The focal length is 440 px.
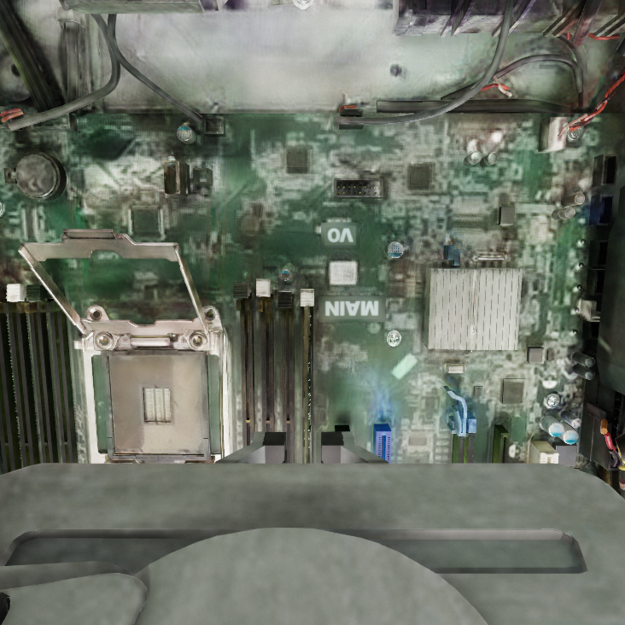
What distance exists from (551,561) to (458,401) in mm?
112

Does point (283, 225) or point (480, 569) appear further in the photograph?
point (283, 225)

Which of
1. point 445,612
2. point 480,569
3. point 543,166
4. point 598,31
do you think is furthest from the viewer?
point 543,166

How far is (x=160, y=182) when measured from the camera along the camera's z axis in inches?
8.26

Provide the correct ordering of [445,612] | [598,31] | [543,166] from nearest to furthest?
1. [445,612]
2. [598,31]
3. [543,166]

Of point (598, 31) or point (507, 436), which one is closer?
point (598, 31)

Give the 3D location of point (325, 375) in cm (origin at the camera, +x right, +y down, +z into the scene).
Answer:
(0.7, 3.2, 22.3)

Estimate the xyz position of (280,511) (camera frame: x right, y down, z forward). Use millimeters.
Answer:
(-9, 56, 124)

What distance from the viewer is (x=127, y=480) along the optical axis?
13.9 cm

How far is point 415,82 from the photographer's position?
0.211m

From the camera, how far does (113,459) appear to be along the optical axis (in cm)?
22.8

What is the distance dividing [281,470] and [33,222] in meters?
0.173

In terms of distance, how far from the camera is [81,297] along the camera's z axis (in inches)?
8.61

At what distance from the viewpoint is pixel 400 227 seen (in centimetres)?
21.2

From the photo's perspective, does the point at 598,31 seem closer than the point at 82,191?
Yes

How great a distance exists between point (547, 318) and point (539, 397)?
41 millimetres

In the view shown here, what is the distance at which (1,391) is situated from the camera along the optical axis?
0.223 meters

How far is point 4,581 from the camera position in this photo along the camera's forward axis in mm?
85

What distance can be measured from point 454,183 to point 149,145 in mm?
146

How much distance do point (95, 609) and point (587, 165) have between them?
24.4cm

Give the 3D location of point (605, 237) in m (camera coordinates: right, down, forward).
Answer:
(0.143, -0.036, 0.211)

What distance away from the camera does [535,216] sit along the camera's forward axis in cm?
21.0

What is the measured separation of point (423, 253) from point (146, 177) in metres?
0.139
